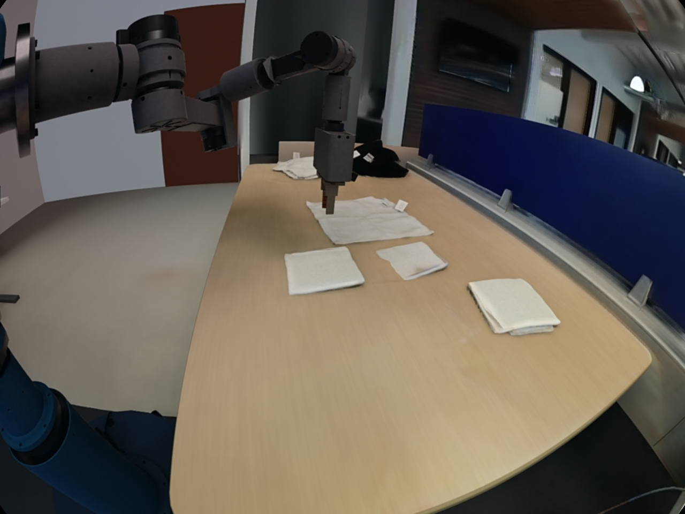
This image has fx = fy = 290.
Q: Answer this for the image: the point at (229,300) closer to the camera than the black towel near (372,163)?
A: Yes
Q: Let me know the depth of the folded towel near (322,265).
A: 59.5 centimeters
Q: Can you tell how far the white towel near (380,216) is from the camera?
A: 88.4 centimeters
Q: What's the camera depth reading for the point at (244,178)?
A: 117.5 centimeters
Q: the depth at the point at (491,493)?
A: 69.6 centimeters
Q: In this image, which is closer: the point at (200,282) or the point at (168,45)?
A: The point at (168,45)
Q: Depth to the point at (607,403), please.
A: 29.4 centimeters
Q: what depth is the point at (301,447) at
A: 27.1 centimeters
